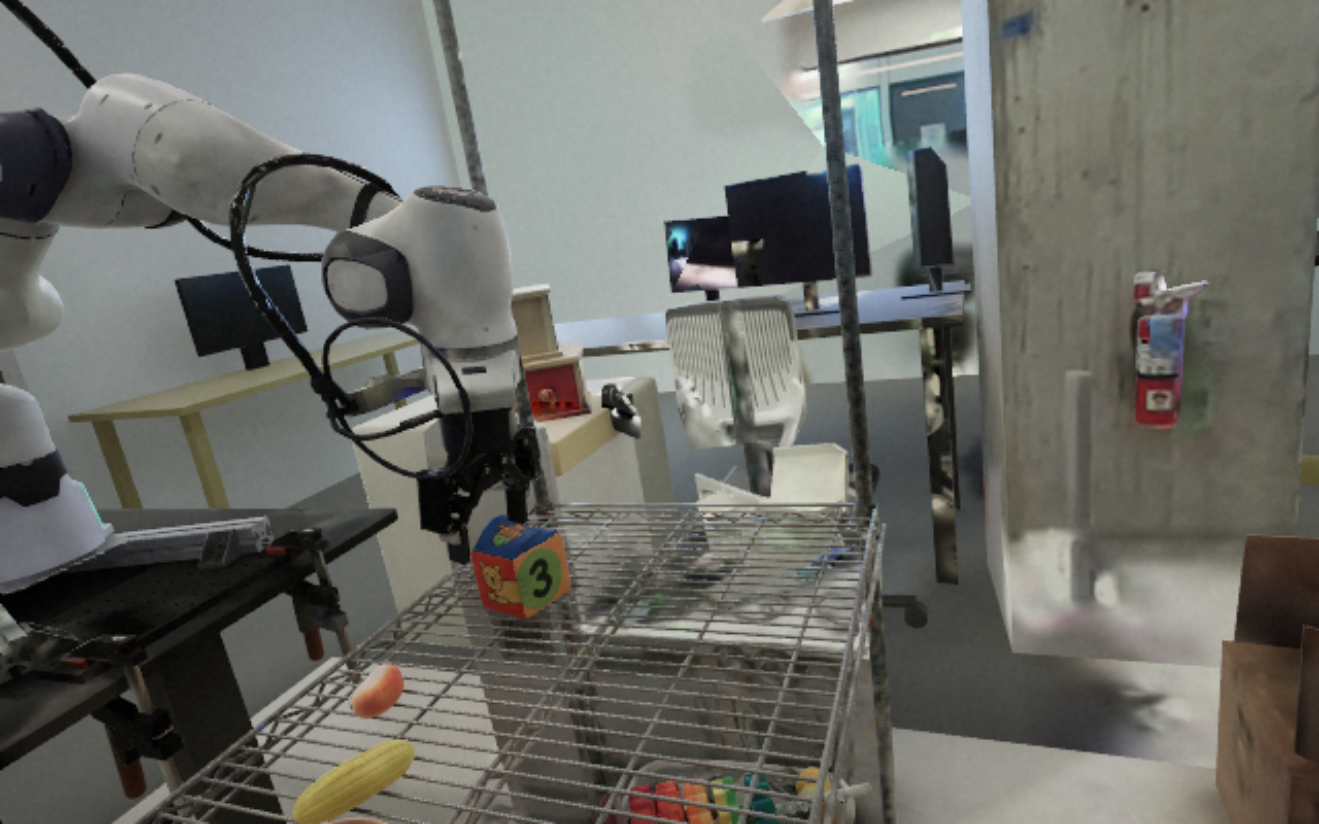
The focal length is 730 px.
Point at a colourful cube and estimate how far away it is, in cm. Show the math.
Pixel: (526, 571)
Endpoints: (476, 574), (566, 554)
Size in the image = √((566 − 476)² + (574 − 554)²) = 92 px
Real size ≈ 10.7 cm
Depth = focal length × real size / size in the image = 730 × 10.7 / 92 = 84.9 cm
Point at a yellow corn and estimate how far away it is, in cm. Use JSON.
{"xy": [386, 757], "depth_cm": 59.7}
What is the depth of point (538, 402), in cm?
138.4
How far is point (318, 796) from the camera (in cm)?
55.7
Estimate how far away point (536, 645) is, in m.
1.324
